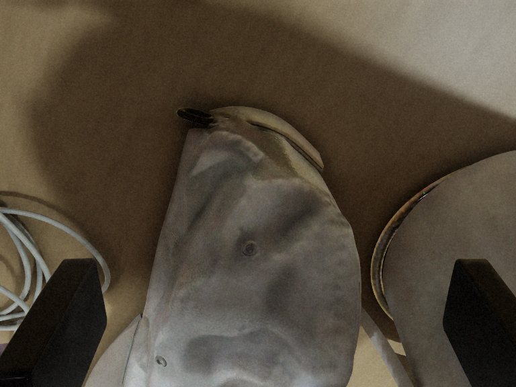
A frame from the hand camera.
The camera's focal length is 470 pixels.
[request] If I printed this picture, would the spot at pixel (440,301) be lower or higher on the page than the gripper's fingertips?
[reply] lower
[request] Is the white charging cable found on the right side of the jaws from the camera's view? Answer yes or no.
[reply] no
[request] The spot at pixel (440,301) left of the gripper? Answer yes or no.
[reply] no
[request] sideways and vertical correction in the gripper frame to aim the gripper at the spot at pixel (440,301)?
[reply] 7.5cm to the right, 5.8cm down
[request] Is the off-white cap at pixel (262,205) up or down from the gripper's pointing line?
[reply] down
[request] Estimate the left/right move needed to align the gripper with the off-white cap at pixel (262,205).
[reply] 0.2cm to the left
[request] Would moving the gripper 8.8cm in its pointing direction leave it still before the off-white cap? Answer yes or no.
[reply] no
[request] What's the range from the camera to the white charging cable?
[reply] 23.5cm
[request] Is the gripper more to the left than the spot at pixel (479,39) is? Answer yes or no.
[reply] yes
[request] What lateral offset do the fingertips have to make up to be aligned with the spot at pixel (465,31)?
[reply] 8.8cm to the right
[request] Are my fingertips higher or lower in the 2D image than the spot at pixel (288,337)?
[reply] higher
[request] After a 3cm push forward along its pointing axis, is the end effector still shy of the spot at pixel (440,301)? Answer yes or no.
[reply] yes
